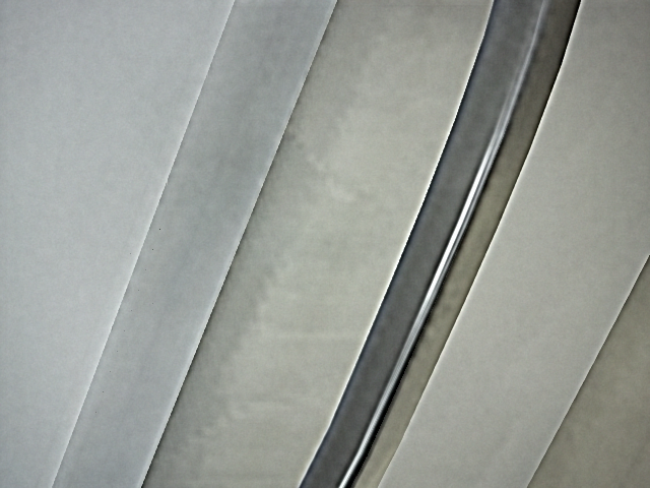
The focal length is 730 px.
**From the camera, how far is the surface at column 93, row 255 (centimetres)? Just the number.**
20.9

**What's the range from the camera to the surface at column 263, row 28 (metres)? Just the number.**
0.198

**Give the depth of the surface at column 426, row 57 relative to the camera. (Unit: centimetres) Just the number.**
29.5

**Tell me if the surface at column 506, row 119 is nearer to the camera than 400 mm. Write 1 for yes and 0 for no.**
1

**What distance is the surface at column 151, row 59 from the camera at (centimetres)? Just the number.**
20.1

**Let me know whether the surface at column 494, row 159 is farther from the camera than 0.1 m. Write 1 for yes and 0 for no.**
1

